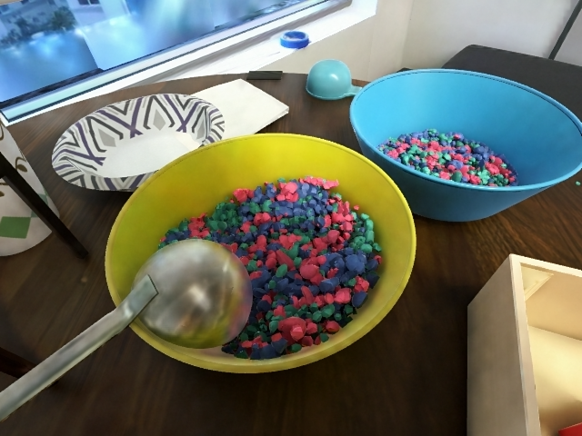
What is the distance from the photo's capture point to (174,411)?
0.181 m

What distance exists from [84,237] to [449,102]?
36.5 cm

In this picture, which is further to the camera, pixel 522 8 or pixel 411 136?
pixel 522 8

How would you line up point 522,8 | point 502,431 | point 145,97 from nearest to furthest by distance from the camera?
point 502,431
point 145,97
point 522,8

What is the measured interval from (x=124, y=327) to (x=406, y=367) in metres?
0.159

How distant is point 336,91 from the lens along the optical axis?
40.5cm

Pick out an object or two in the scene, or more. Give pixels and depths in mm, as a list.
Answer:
- blue bowl (468,108): 318 mm
- long metal ladle (195,279): 147 mm
- yellow bowl (217,161): 246 mm
- patterned paper plate (141,125): 370 mm

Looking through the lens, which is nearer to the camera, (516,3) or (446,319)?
(446,319)

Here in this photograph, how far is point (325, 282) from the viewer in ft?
0.595

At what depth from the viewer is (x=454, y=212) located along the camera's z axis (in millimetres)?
240

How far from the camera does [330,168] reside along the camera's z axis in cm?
24.2

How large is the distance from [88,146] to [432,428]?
1.237ft

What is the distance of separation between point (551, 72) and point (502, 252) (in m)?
1.194

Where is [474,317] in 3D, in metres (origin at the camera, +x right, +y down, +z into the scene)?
(0.114, 0.062, 0.199)

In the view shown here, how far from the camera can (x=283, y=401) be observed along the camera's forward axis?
0.182 metres

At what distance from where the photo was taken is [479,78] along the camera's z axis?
0.306 metres

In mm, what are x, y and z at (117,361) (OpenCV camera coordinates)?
(-108, 90, 200)

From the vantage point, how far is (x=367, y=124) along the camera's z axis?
0.994 ft
